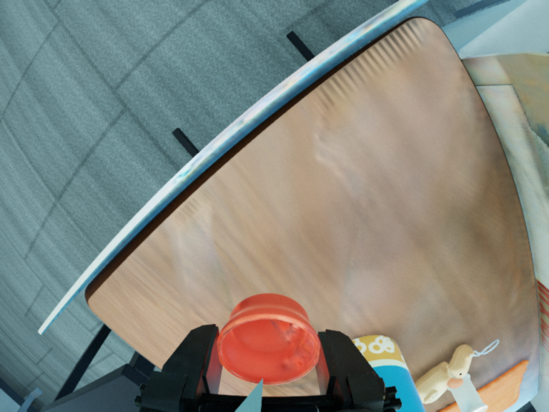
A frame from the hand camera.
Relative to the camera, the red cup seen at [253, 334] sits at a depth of 141mm.
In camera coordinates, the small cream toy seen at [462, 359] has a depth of 190mm.
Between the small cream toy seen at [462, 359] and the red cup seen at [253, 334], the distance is 199mm.
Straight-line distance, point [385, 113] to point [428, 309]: 151mm.
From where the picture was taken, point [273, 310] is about 112mm away.
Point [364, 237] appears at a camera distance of 168mm.
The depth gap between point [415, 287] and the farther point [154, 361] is 31mm.
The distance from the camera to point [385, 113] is 144mm.
